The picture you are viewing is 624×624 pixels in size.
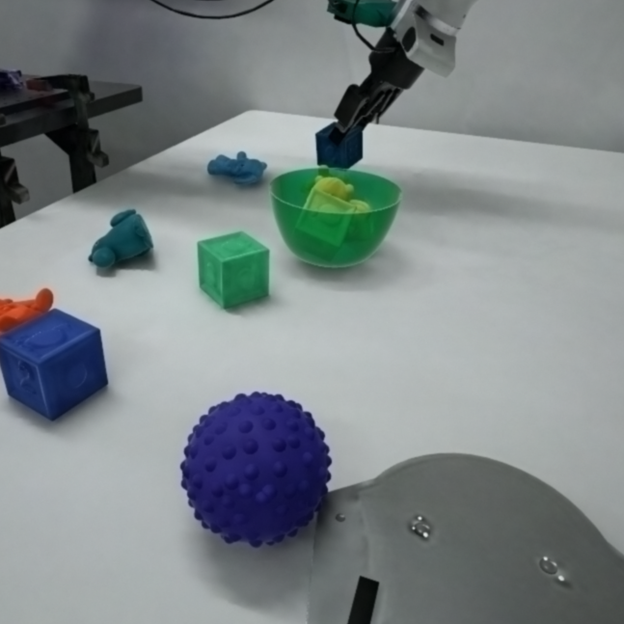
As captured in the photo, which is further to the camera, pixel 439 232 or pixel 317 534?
pixel 439 232

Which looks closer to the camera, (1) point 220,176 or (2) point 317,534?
(2) point 317,534

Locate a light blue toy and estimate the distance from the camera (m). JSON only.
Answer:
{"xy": [245, 171], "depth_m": 0.866}

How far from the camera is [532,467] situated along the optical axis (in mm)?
402

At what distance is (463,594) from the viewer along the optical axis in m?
0.296

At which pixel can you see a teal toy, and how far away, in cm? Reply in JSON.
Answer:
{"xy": [130, 234], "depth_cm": 60.5}

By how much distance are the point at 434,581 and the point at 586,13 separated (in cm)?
112.6

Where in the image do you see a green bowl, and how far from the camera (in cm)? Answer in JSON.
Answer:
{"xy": [300, 225], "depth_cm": 58.8}

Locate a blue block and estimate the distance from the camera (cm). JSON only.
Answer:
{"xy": [48, 350], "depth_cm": 39.8}

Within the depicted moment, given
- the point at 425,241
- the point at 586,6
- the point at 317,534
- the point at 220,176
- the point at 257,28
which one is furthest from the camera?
the point at 257,28

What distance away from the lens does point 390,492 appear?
0.349 m

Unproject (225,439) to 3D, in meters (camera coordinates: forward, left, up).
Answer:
(0.299, 0.046, -0.067)

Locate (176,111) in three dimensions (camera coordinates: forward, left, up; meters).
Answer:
(1.414, 0.349, 0.515)

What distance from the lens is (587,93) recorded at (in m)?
1.121

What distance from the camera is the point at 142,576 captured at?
0.314 metres

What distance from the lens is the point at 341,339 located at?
1.719ft

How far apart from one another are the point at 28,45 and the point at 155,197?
3.265 ft

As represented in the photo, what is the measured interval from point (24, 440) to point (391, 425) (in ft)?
0.868

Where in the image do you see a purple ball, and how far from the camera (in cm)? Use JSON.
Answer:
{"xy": [256, 454], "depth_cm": 29.3}

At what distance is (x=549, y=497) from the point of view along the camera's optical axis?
0.354 m

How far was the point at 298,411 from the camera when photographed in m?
0.319

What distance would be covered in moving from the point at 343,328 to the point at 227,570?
26.6 centimetres

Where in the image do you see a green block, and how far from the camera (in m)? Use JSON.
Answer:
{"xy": [242, 262], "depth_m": 0.543}
